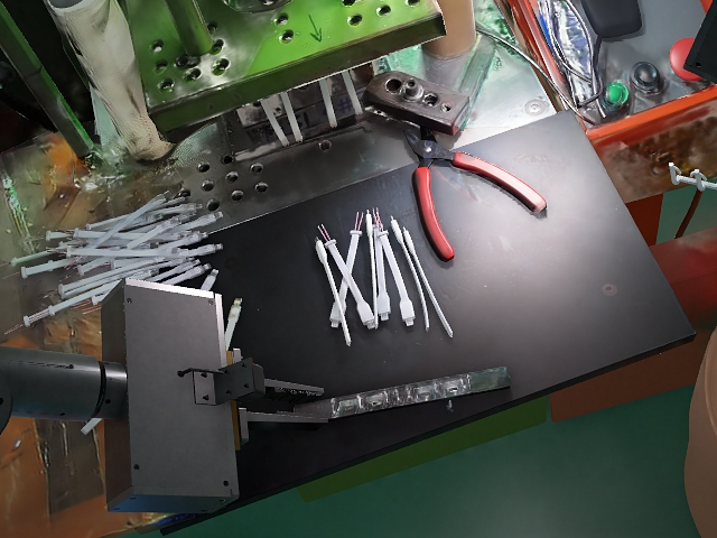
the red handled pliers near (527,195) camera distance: 89.5 centimeters
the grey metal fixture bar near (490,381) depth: 80.1 centimeters
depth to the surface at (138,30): 88.6 centimeters
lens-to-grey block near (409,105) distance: 94.3 centimeters
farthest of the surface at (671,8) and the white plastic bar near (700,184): the surface at (671,8)
